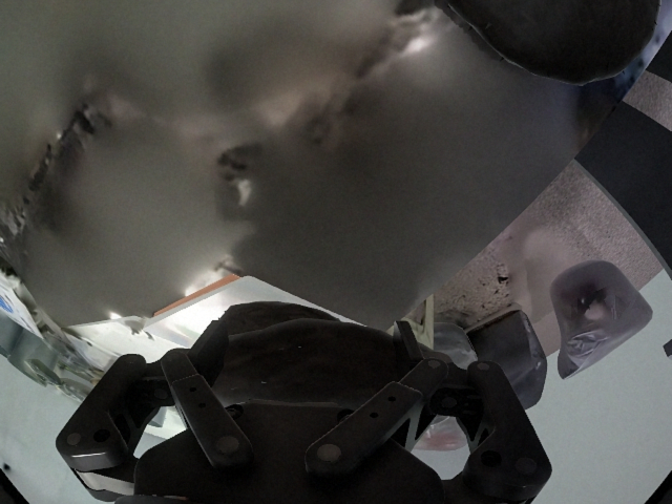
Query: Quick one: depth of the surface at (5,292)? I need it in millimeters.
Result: 396 millimeters
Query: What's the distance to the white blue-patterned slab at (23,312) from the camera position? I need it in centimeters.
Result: 44.8 centimeters
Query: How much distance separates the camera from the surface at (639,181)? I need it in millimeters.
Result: 231 millimeters
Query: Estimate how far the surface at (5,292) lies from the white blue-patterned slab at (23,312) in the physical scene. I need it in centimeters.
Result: 7.6 centimeters
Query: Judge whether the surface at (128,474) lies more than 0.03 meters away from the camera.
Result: yes
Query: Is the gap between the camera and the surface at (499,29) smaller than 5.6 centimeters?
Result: no
